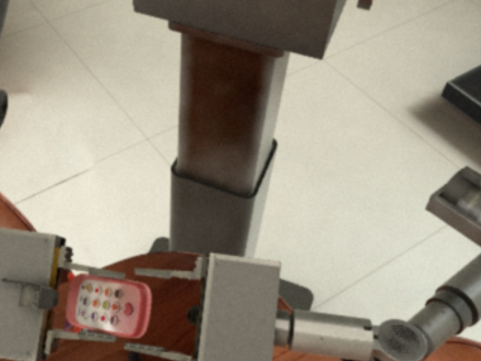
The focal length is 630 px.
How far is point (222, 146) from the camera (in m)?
1.022
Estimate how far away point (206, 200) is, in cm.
112.6
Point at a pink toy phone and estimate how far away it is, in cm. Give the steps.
Location: (101, 308)
Opposite edges: (104, 332), (110, 277)
Size in pixels = √((110 − 104)² + (332 − 277)²) = 55 px
Actual size ≈ 6.6 cm
Distance from the camera = focal length × actual size ÷ size in pixels = 630 × 6.6 ÷ 55 = 75.6 cm
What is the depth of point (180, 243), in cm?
126.3
